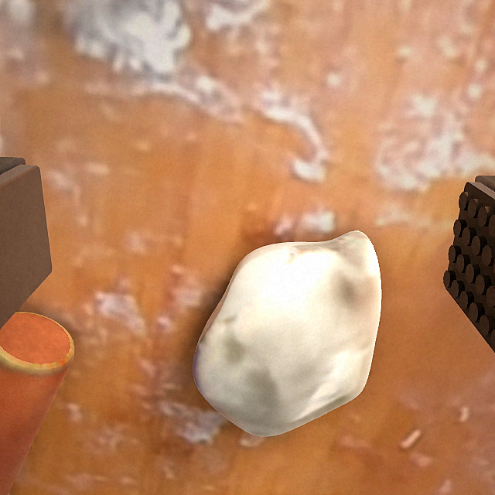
Lining up the fingers on the dough ball at pixel (312, 343) means moving them 0.019 metres right and 0.055 metres down.
To bring the jaws onto point (209, 362) vertically in the wrist view, the gripper should travel 0.065 metres down.
Out of point (427, 401) and point (178, 186), the TCP is closer to point (178, 186).
The lateral correction needed for point (209, 362) is to the left.
